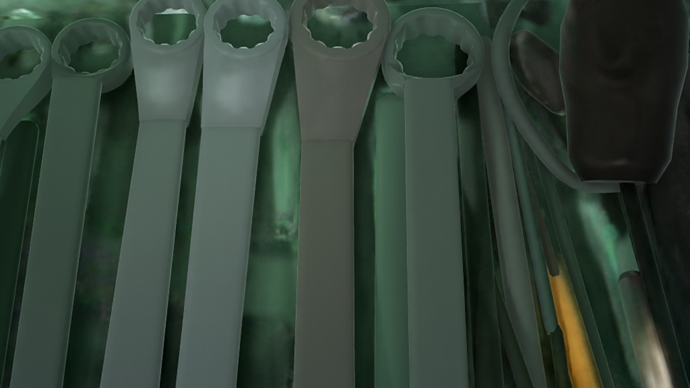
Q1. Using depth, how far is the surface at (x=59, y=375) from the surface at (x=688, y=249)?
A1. I get 218 millimeters.

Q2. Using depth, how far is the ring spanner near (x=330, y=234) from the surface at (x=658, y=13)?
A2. I get 136 millimeters.

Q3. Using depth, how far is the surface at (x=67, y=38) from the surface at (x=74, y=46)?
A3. I get 7 millimeters.

